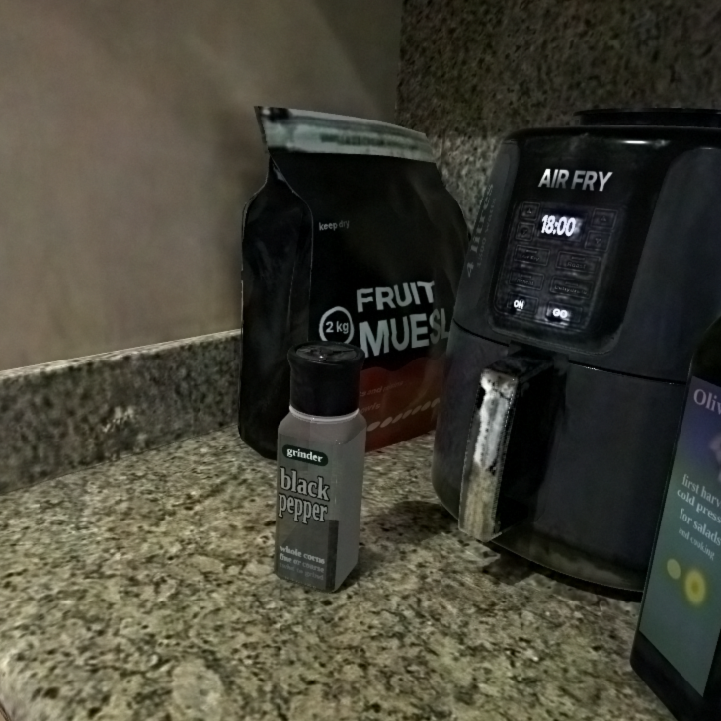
Range to the small spice jar at (328, 382)? (in inches)
Approximately 17.4 inches
In three-dimensional space, how far apart are the small spice jar at (328, 382) and the spot at (213, 300)? (in inches)
Approximately 12.9 inches
Now determine: the spot at (574, 679) or the spot at (213, 300), which is farther from the camera?
The spot at (213, 300)
Is the spot at (520, 127) less than 20 inches out from the lens?
No
How far back from the lens is the spot at (231, 250)? (in inches)
Approximately 28.8 inches
Which is nearer to us in this shot, the spot at (418, 200) or the spot at (175, 670)?
The spot at (175, 670)
Estimate depth: the spot at (229, 286). (in inches)
Approximately 29.2 inches
